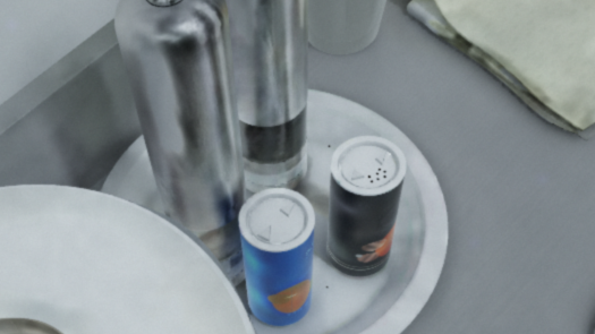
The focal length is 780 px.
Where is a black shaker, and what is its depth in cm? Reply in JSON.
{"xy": [372, 169], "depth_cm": 42.4}
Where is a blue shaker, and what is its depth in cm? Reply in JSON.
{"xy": [286, 301], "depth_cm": 45.2}
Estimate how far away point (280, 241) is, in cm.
40.8
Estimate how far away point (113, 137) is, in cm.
54.3
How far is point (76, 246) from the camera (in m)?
0.19
